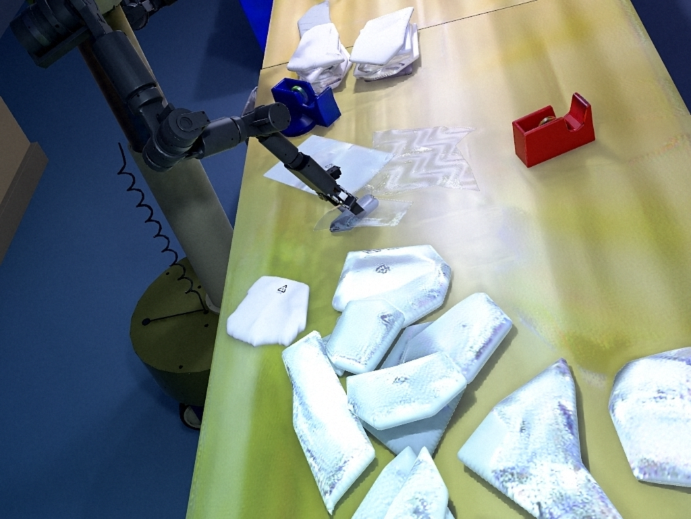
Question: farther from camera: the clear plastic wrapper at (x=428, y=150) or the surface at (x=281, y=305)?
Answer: Probably the clear plastic wrapper at (x=428, y=150).

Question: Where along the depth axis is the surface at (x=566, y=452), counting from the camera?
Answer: The camera is 1.41 m from the surface at (x=566, y=452).

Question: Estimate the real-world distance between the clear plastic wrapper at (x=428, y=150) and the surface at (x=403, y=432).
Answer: 0.91 m

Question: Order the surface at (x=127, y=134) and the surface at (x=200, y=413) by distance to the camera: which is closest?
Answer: The closer one is the surface at (x=127, y=134).

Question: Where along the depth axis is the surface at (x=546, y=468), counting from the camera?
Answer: Estimated at 1.39 m.

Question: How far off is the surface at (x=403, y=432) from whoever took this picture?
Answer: Roughly 1.56 m from the viewpoint.

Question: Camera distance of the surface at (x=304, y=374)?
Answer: About 1.71 m.

